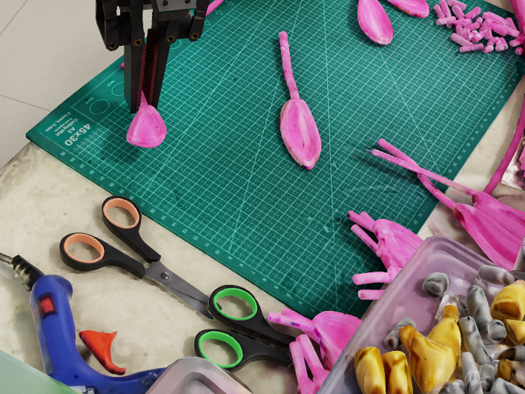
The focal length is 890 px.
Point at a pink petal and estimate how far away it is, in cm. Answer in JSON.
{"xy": [152, 135], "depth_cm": 70.6}
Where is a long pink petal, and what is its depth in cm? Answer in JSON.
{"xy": [373, 28], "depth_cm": 85.7}
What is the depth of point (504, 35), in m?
0.873
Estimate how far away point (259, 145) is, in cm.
74.7
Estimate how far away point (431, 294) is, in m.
0.553
